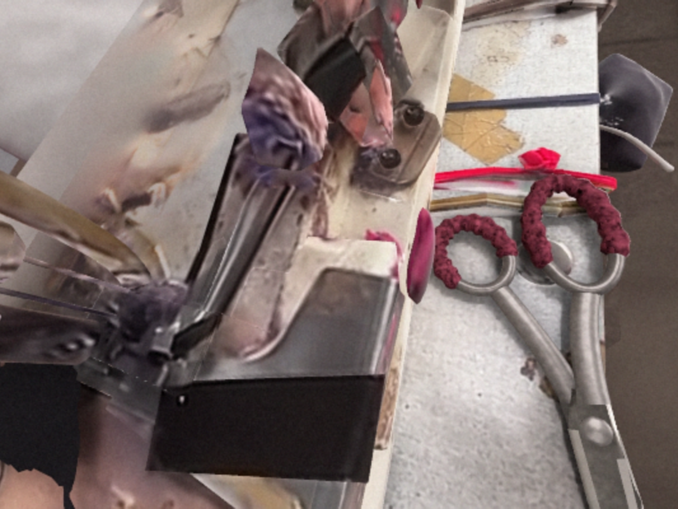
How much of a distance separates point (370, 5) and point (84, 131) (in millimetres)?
141

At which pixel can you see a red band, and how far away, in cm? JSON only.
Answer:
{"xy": [536, 171], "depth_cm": 17.8}

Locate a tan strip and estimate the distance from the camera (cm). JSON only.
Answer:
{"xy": [467, 200], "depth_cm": 18.6}

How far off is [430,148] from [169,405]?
12.9 cm

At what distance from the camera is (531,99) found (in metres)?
0.21

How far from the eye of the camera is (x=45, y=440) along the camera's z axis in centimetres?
7.6

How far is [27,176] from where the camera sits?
0.463ft

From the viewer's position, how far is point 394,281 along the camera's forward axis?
7.0cm

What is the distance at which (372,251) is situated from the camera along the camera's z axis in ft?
0.24

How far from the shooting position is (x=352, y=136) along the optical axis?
13.2 centimetres

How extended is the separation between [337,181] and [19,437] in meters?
0.12

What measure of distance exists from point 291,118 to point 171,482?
0.09 meters

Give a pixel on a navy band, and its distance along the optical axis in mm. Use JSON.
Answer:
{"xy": [491, 106], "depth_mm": 215}

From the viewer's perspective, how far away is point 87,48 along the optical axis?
49.9 cm

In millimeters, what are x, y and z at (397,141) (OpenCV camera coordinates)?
(26, -50, 133)

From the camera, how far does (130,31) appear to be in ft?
0.57

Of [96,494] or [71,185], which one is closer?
[96,494]

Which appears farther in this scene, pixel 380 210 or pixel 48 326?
pixel 380 210

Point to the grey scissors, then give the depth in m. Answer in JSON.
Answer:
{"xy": [595, 414], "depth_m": 0.129}

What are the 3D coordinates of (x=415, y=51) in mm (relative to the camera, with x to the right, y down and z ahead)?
(40, -106, 158)

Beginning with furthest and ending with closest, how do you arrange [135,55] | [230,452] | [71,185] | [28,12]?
1. [28,12]
2. [135,55]
3. [71,185]
4. [230,452]
